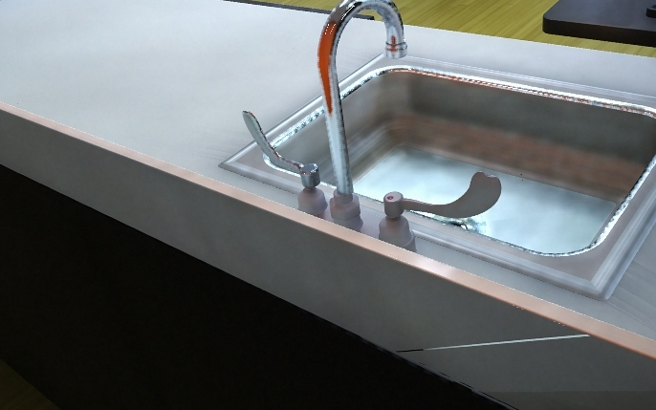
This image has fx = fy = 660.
How far are point (266, 387) and the faucet handle located at (314, 181) from each other (cm)? No need to be exact. Number only.
25
How far away from the viewer does the faucet spout located at (325, 61) sit (cm)? No need to be exact. Number only.
56
how far away is the faucet handle located at (314, 181) from the camera in this shot
I need it in cm. No need to be exact. Number only.
67
Estimate the distance from the camera to point (182, 39). I need it in cm. No need to be exact. Number only.
123
Between point (533, 343) and the faucet spout located at (325, 61), how far is it (cm)? No need to be exact. Number only.
28
